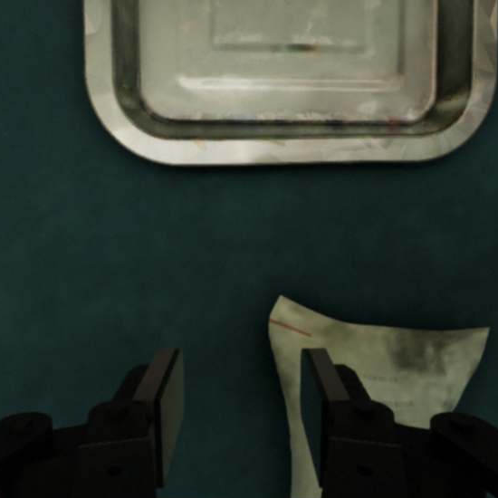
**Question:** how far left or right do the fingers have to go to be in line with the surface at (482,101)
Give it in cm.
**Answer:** 10.8 cm right

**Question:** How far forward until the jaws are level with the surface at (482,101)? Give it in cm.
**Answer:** 10.5 cm

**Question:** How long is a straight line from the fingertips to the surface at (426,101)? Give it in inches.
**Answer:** 6.9 in

